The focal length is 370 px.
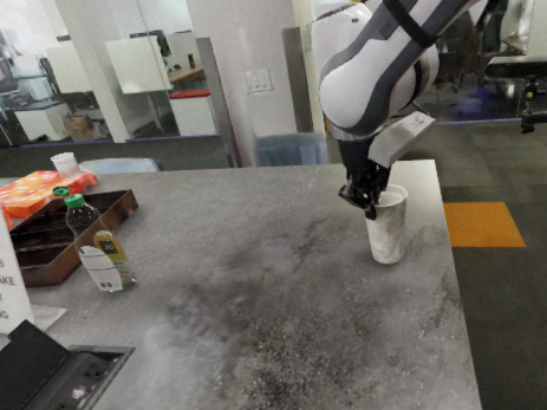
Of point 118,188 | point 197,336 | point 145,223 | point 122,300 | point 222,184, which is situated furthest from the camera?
point 118,188

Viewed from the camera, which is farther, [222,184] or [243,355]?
[222,184]

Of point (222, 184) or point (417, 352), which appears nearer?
point (417, 352)

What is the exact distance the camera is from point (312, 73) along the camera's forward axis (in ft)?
7.984

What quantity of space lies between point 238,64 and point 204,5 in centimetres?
33.3

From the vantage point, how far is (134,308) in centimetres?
78.5

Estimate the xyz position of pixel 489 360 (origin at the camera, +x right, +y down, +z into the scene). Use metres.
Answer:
(0.966, 0.699, 1.491)

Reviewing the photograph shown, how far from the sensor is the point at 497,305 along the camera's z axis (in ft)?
5.725

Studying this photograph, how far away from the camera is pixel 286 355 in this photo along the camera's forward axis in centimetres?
59.6

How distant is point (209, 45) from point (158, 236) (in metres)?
1.604

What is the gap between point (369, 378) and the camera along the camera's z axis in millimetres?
522

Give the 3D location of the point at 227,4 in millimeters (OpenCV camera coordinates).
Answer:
(-227, -1085, 2141)

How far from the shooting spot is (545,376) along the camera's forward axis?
4.485 ft

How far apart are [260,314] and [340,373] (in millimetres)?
201

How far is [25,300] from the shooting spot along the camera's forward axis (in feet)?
2.460

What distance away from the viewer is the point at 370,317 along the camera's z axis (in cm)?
62.5

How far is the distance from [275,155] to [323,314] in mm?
1925
